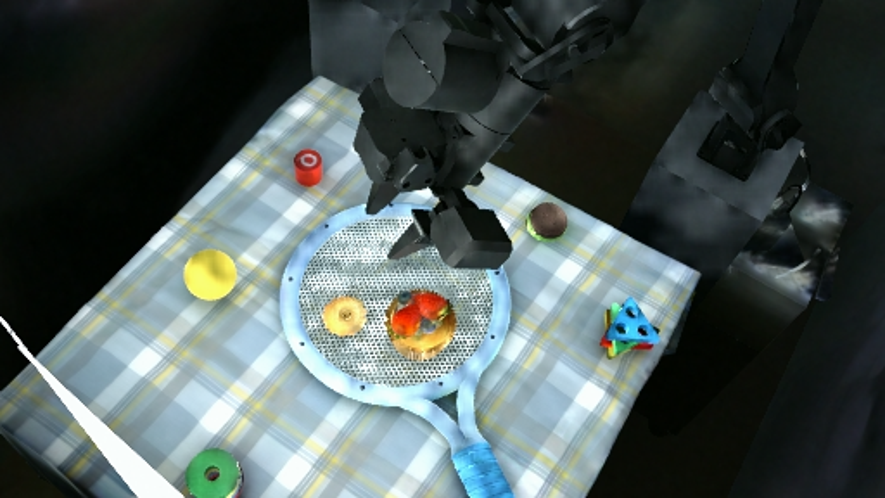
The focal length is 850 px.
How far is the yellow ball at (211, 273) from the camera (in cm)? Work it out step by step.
Physical size ≈ 4.8 cm
Edges: (186, 286), (232, 263)
Apparent size = √((232 - 186)² + (286 - 263)²) = 51 px
Distance = focal length × physical size / apparent size = 850 × 4.8 / 51 = 80.0 cm
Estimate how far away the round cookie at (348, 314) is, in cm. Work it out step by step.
Physical size ≈ 4.2 cm
Edges: (323, 319), (366, 312)
Apparent size = √((366 - 323)² + (319 - 312)²) = 44 px
Distance = focal length × physical size / apparent size = 850 × 4.2 / 44 = 81.1 cm
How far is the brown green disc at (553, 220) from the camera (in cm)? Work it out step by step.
Physical size ≈ 3.9 cm
Edges: (531, 220), (566, 220)
Apparent size = 566 - 531 = 35 px
Distance = focal length × physical size / apparent size = 850 × 3.9 / 35 = 94.7 cm
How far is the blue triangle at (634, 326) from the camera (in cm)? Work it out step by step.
Physical size ≈ 4.7 cm
Edges: (616, 316), (658, 341)
Apparent size = √((658 - 616)² + (341 - 316)²) = 49 px
Distance = focal length × physical size / apparent size = 850 × 4.7 / 49 = 81.5 cm
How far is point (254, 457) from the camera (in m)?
0.769
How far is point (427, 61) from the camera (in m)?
0.559
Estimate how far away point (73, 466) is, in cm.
75.0
